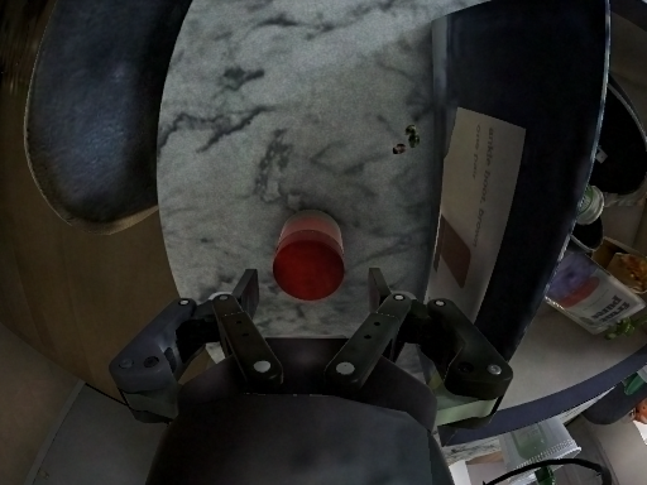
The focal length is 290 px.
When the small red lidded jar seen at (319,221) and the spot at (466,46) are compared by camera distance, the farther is the small red lidded jar seen at (319,221).
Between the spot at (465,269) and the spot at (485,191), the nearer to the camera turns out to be the spot at (485,191).
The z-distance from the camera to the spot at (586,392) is 17cm.
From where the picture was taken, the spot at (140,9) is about 14cm away.
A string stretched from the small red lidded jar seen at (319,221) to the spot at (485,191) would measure 11cm.
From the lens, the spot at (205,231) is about 22cm away.
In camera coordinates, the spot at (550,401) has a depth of 18cm.
